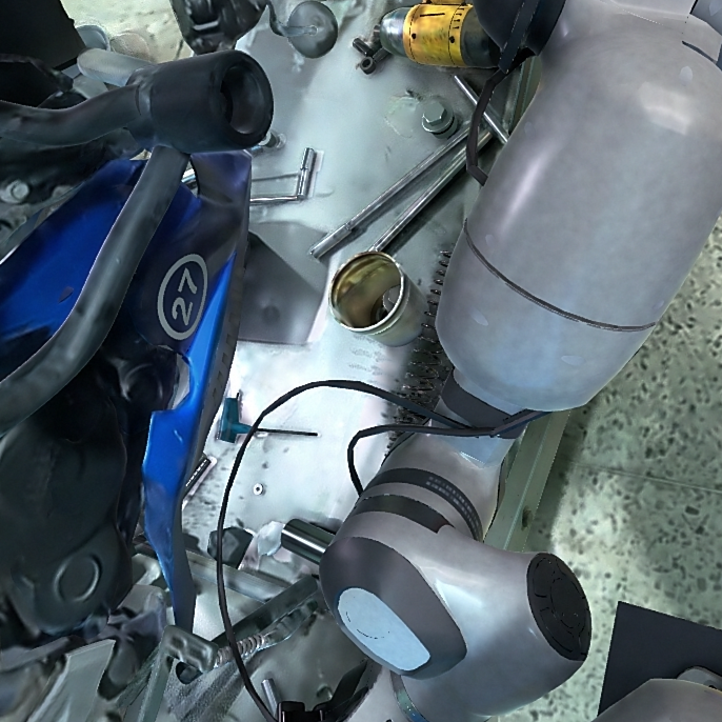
Now find how far the long silver rod seen at (x=457, y=163) is from the hollow metal cylinder seen at (x=359, y=283). Use a full sentence.
The actual distance between the hollow metal cylinder seen at (x=359, y=283) and the long silver rod seen at (x=457, y=163) is close to 185 millimetres.

Work out how far the blue handled screwdriver seen at (x=232, y=430) is from the spot at pixel (x=524, y=522). Use a full sentence.
The spot at pixel (x=524, y=522) lies at a distance from the blue handled screwdriver seen at (x=232, y=430) of about 471 millimetres.

Depth estimate for the spot at pixel (x=97, y=142), please. Use a full sentence.
The distance from the camera to the spot at pixel (x=97, y=142) is 528 millimetres.

Find the distance between the hollow metal cylinder seen at (x=359, y=283) and the camera. Use a full sentence.
In this image, the depth of the hollow metal cylinder seen at (x=359, y=283) is roughly 883 millimetres.

Find the distance between the dark coil spring seen at (x=429, y=399) and the camera. Use a full sentence.
The dark coil spring seen at (x=429, y=399) is at a depth of 829 millimetres.

In three-dimensional space, how far apart are the dark coil spring seen at (x=429, y=399) and the silver metal rod seen at (x=346, y=231)? Use a full sentence.
Between the dark coil spring seen at (x=429, y=399) and the silver metal rod seen at (x=346, y=231), the distance is 257 millimetres.

Give me the depth of the long silver rod seen at (x=457, y=163). Use a full sentence.
From the viewpoint of this photo, the long silver rod seen at (x=457, y=163) is 898 millimetres away.

